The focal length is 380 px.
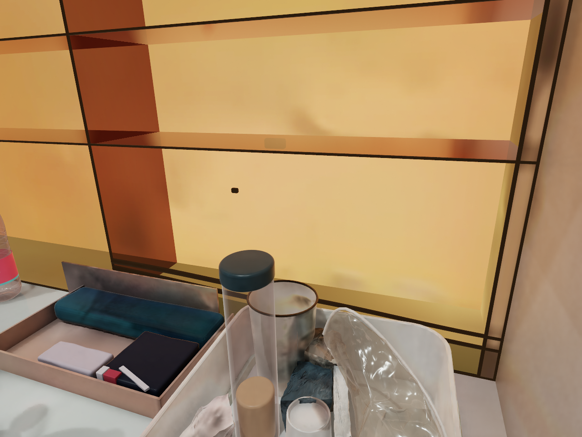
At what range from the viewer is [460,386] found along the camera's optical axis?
0.474 meters

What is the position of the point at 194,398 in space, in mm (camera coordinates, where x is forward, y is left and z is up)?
(383, 99, -184)

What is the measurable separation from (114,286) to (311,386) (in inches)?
16.38

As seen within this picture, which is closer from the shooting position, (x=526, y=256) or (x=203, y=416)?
(x=203, y=416)

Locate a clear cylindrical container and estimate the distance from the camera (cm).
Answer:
(246, 342), 33.5 cm

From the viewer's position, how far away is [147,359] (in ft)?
1.566

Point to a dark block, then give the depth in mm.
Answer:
[301,376], 404 mm

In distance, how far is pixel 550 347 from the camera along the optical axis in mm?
308

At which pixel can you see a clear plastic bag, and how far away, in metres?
(383, 380), 0.324 metres

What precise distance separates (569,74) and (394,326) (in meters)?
0.310

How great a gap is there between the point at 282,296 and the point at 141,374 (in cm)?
19.3

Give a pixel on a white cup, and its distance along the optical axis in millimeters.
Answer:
(317, 418), 359 millimeters

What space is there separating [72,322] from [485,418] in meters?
0.604

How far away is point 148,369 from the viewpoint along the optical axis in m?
0.460

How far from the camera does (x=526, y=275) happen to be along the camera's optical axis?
1.293 feet

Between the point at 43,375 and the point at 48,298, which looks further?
the point at 48,298

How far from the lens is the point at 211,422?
36.0 cm

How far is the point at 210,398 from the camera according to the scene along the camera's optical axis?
1.362 feet

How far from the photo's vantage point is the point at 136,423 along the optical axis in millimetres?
431

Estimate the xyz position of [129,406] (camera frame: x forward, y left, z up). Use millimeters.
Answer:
(443, 190, -222)

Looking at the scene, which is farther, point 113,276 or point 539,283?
point 113,276
